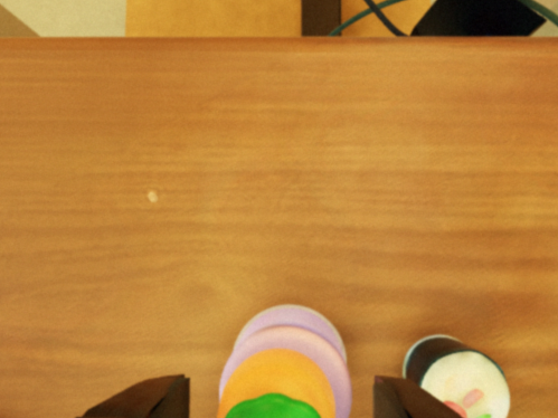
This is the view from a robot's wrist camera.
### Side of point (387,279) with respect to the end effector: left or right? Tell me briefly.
Hmm, right.

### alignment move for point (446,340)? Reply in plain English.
0.065 metres right and 0.009 metres up to line up with point (446,340).

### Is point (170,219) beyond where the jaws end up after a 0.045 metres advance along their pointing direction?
Yep

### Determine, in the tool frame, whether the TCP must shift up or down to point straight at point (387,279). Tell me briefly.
Move the gripper up.

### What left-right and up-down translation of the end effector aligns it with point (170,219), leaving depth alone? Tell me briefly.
It needs 0.053 metres left and 0.058 metres up.

